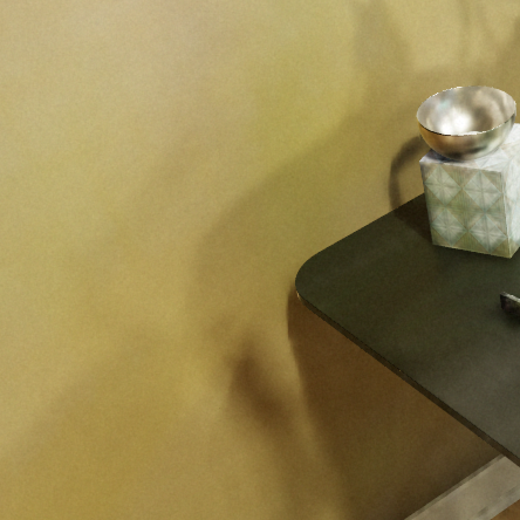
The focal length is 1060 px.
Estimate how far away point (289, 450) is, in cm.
161.5
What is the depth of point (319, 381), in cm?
158.3
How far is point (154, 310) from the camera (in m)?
1.368
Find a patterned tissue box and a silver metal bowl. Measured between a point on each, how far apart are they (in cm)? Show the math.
Patterned tissue box: at (492, 214), depth ≈ 132.4 cm
Silver metal bowl: at (467, 101), depth ≈ 136.3 cm
Difference across the image ≈ 15.3 cm
Depth difference = 136.3 - 132.4 = 3.9 cm
Distance = sqrt(difference across the image^2 + depth difference^2) = sqrt(15.3^2 + 3.9^2) = 15.8 cm
